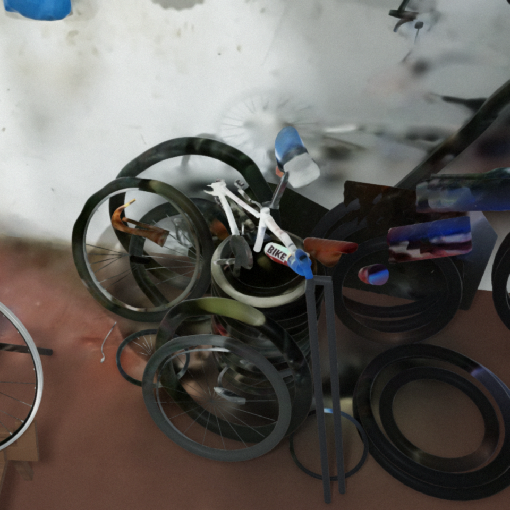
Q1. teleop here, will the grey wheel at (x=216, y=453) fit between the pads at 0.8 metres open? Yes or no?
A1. Yes

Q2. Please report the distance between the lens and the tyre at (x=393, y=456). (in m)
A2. Approximately 2.36 metres

